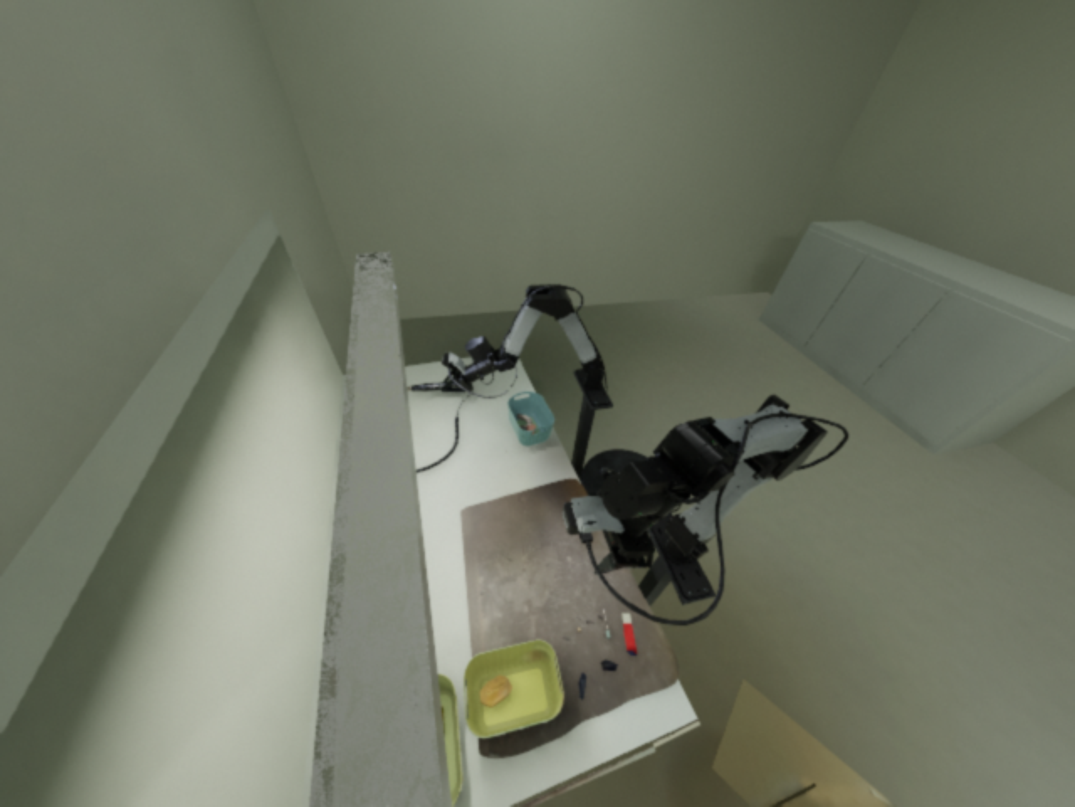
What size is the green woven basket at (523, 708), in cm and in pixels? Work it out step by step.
Actual span ≈ 16.9 cm
Edges: (463, 700), (560, 676)
Span in the image = √((560 - 463)² + (700 - 676)²) = 100 px
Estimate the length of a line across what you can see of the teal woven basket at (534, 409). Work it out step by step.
Actual span ≈ 12.9 cm
Edges: (512, 426), (549, 408)
Span in the image = √((549 - 512)² + (426 - 408)²) = 41 px
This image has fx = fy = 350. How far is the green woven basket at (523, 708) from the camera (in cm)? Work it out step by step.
Distance from the camera = focal length × actual span / span in the image = 350 × 16.9 / 100 = 59.1 cm
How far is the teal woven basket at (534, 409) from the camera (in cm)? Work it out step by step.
Distance from the camera = focal length × actual span / span in the image = 350 × 12.9 / 41 = 110.1 cm
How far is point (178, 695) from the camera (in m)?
0.373
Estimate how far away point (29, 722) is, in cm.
25.2
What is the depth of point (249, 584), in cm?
52.5
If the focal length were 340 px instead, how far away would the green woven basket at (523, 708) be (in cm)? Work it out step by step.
Distance from the camera = focal length × actual span / span in the image = 340 × 16.9 / 100 = 57.5 cm
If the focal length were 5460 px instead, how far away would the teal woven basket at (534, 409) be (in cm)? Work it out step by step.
Distance from the camera = focal length × actual span / span in the image = 5460 × 12.9 / 41 = 1717.9 cm
